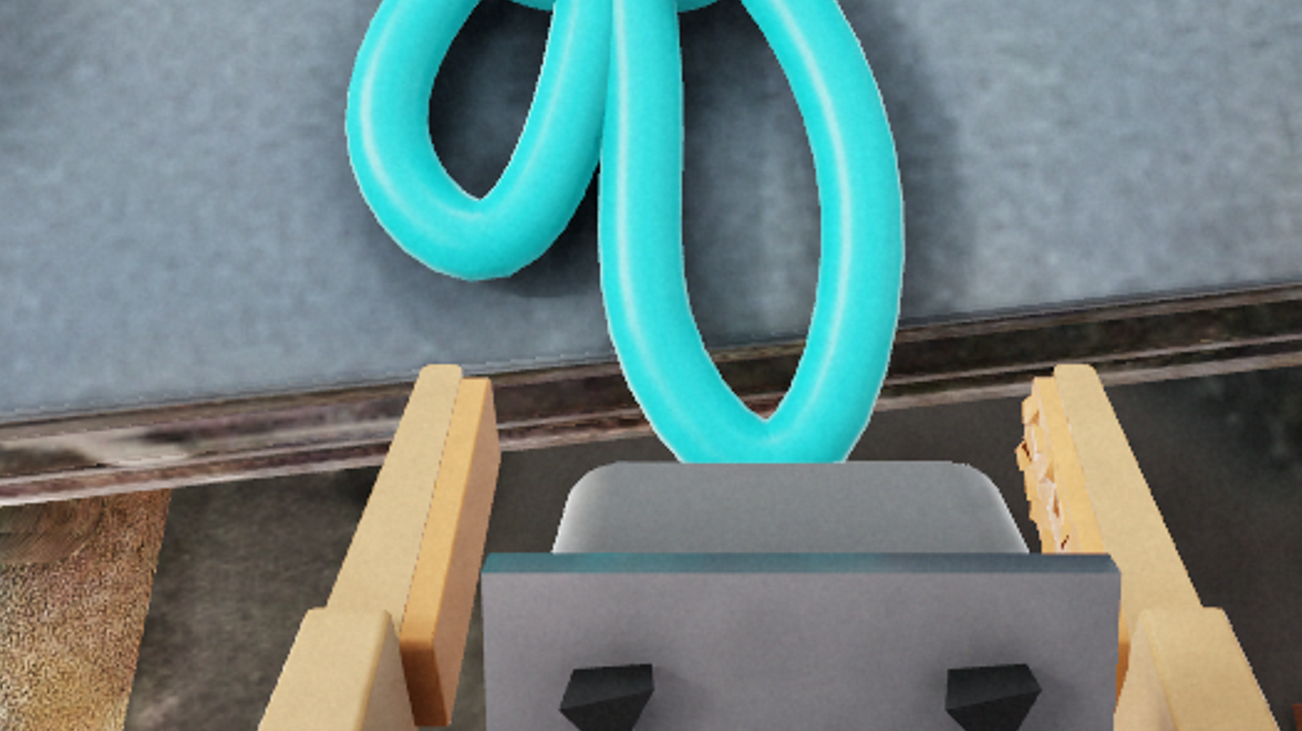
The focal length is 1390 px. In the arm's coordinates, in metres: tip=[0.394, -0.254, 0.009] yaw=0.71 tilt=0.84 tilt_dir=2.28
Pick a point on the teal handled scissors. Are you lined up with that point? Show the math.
Teal handled scissors: pixel (613, 80)
Going straight down, the gripper lands at: (752, 442)
Gap right in the picture ≈ -0.019 m
Gap up in the picture ≈ 0.050 m
Picture right, in the arm's axes = (cos(yaw), sin(yaw)) = (cos(0.71), sin(0.71)) = (0.758, 0.652)
Picture up, in the arm's axes = (-sin(yaw), cos(yaw)) = (-0.652, 0.758)
Move = gap right * picture right + gap up * picture up = -0.019 * (0.758, 0.652) + 0.050 * (-0.652, 0.758) = (-0.047, 0.026) m
New position = tip + move = (0.394, -0.254) + (-0.047, 0.026) = (0.347, -0.228) m
Distance to move = sqrt((-0.047)^2 + 0.026^2) = 0.054 m
Lined up (within 0.02 m)? 0.054 >= 0.02, so no
